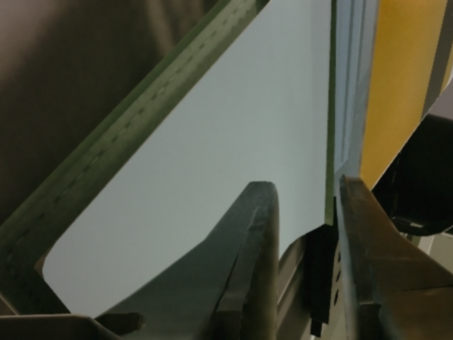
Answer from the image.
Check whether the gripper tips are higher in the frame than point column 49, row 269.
Yes.
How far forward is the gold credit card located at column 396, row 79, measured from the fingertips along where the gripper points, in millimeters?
About 31 millimeters along the axis.
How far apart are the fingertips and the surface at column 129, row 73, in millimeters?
Distance is 39 millimeters.
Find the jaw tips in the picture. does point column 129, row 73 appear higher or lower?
Point column 129, row 73 is higher in the picture.
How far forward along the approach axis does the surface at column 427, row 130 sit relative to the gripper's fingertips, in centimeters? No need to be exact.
15 centimeters more.
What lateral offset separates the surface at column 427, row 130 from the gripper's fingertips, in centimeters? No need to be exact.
Roughly 8 centimeters right for the surface at column 427, row 130.
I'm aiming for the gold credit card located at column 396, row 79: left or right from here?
My answer: right.
